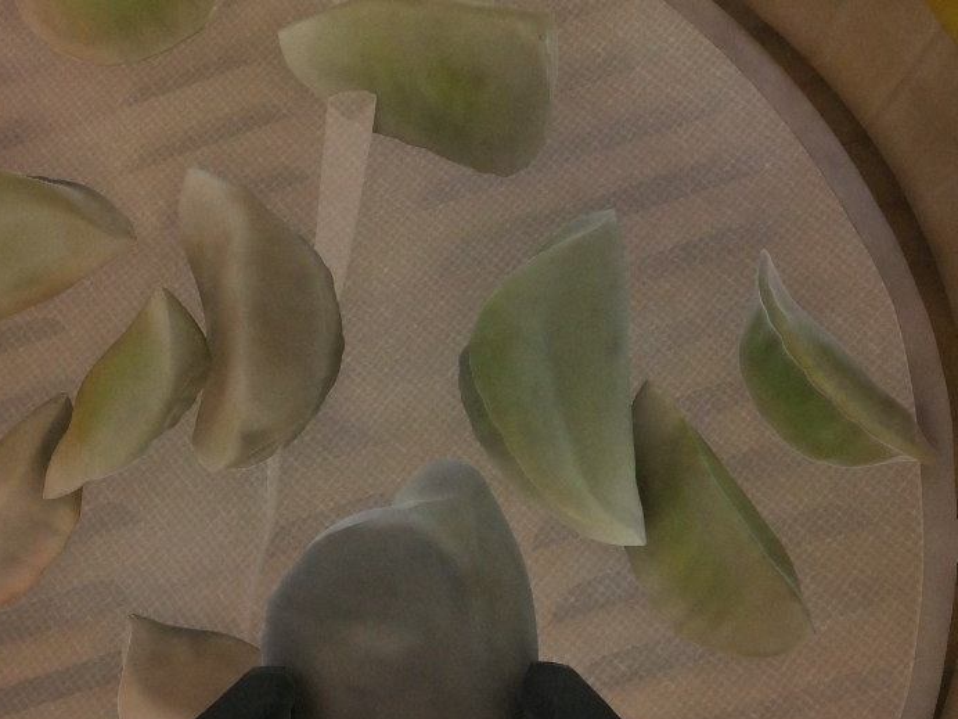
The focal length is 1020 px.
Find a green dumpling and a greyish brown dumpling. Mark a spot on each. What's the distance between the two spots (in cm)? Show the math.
Green dumpling: at (834, 423), depth ≈ 17.1 cm
Greyish brown dumpling: at (230, 261), depth ≈ 18.5 cm
Gap in the image plane ≈ 10.8 cm
Depth gap = 18.5 − 17.1 = 1.4 cm
Distance = √(gap in the image plane² + depth gap²) = √(10.8² + 1.4²) = 10.9 cm
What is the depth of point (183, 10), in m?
0.21
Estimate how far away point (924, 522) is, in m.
0.18
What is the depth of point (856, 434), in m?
0.17
